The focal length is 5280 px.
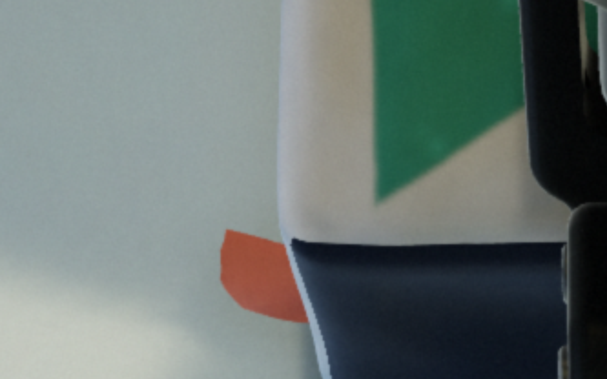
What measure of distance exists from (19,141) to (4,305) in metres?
0.02

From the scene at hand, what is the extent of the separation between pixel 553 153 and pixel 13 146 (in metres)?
0.15

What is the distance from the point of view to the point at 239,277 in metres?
0.56

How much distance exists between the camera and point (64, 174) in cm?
61.3

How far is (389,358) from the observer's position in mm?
568

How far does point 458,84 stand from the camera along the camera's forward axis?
20.84 inches

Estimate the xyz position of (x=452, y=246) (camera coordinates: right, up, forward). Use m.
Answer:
(0.015, -0.006, 0.530)

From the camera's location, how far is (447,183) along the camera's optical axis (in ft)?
1.73

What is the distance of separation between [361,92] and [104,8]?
9.1cm

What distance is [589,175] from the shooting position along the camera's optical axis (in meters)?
0.48

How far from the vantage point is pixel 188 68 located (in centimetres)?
61.4

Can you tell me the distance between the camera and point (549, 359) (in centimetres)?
56.7

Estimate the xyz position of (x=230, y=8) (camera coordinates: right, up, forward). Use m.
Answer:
(-0.008, 0.021, 0.615)

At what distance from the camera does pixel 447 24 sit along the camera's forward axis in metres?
0.53

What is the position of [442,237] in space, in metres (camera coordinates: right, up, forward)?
(0.014, -0.005, 0.529)

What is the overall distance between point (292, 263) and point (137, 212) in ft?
0.23
